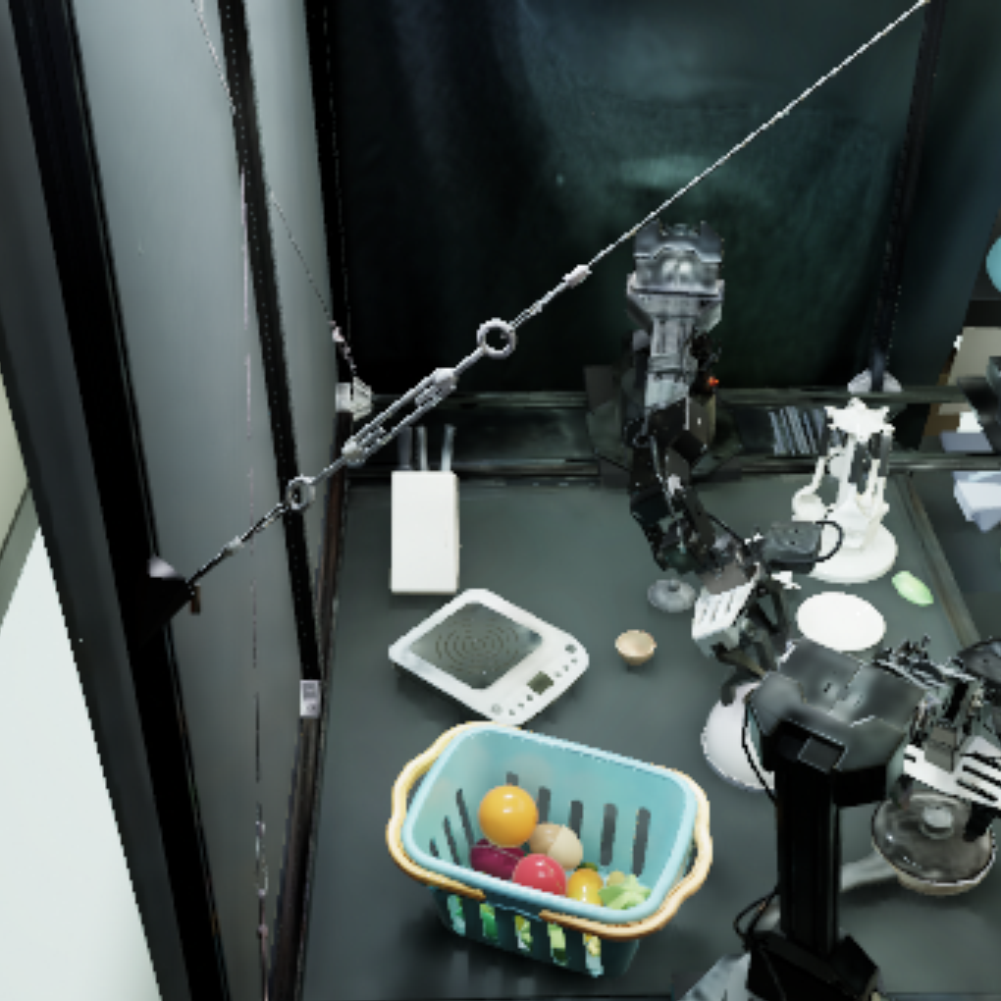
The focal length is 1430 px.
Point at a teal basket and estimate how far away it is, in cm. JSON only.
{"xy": [672, 814], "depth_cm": 130.7}
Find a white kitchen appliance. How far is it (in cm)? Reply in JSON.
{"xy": [448, 658], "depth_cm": 156.6}
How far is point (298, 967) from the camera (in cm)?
127.1
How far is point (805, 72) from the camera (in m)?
1.806
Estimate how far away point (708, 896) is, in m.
1.356
